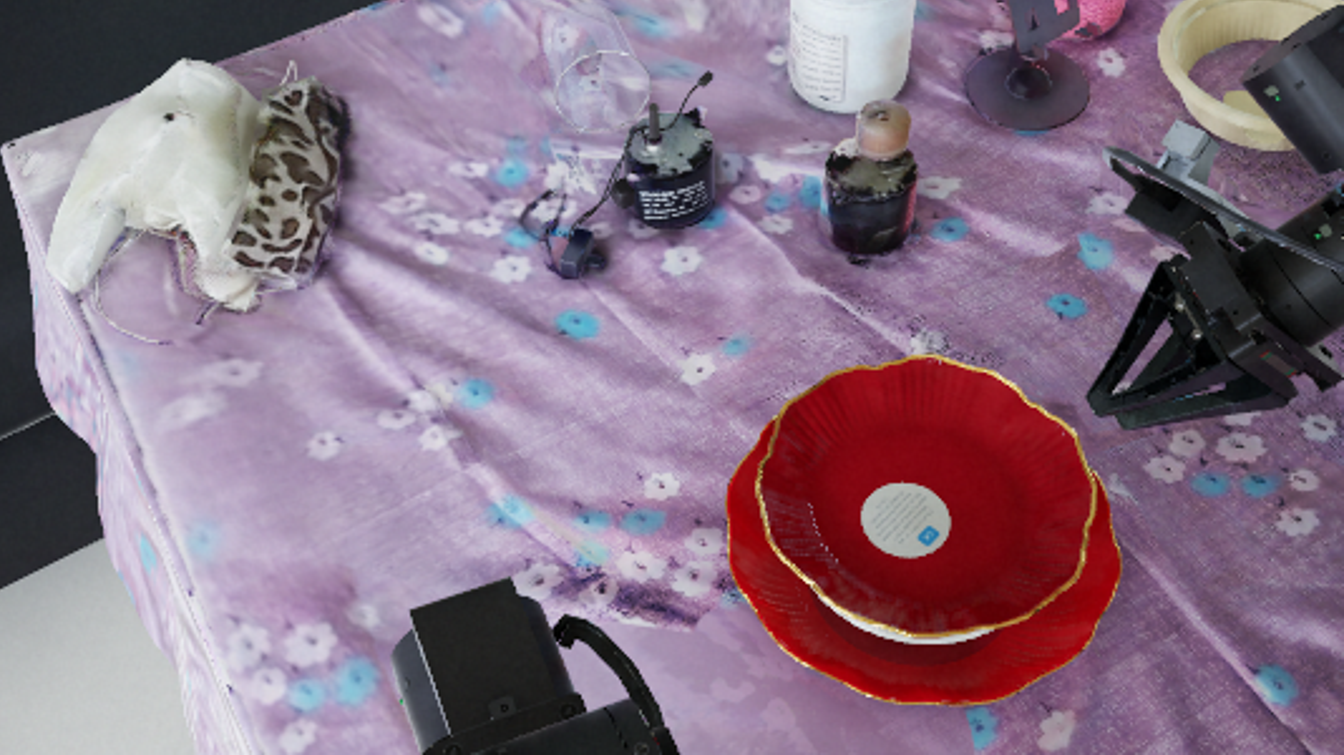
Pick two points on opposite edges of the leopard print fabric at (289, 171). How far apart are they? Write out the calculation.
Actual size: about 6.3 cm
Opposite edges: (249, 160), (336, 184)
Apparent size = sqrt((336 - 249)^2 + (184 - 160)^2) = 90 px
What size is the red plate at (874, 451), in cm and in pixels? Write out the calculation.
Actual size: about 17.2 cm
Opposite edges: (768, 446), (1086, 546)
Apparent size = sqrt((1086 - 768)^2 + (546 - 446)^2) = 333 px
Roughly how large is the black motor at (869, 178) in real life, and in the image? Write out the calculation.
Actual size: about 10.0 cm
Opposite edges: (869, 103), (869, 254)
Apparent size = 254 - 103 = 151 px
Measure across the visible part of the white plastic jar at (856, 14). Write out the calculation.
Actual size: about 8.3 cm
Opposite edges: (790, 13), (913, 16)
Apparent size = sqrt((913 - 790)^2 + (16 - 13)^2) = 123 px
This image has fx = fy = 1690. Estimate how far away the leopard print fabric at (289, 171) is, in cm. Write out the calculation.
Depth = focal length * actual size / apparent size = 1690 * 6.3 / 90 = 118.3 cm
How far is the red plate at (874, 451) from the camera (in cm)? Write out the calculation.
Depth = focal length * actual size / apparent size = 1690 * 17.2 / 333 = 87.3 cm
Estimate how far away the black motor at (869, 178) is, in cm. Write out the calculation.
Depth = focal length * actual size / apparent size = 1690 * 10.0 / 151 = 111.9 cm
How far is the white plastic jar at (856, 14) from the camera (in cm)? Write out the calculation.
Depth = focal length * actual size / apparent size = 1690 * 8.3 / 123 = 114.0 cm
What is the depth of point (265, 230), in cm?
115.0
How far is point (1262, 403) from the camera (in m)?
0.850
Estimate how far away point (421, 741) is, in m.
0.563
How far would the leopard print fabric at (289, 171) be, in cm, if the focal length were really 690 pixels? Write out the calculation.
Depth = focal length * actual size / apparent size = 690 * 6.3 / 90 = 48.3 cm
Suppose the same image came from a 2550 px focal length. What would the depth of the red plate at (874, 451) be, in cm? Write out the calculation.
Depth = focal length * actual size / apparent size = 2550 * 17.2 / 333 = 131.7 cm
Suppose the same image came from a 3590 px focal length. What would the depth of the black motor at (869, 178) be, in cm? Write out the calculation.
Depth = focal length * actual size / apparent size = 3590 * 10.0 / 151 = 237.7 cm
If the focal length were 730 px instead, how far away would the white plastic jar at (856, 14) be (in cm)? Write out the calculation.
Depth = focal length * actual size / apparent size = 730 * 8.3 / 123 = 49.3 cm
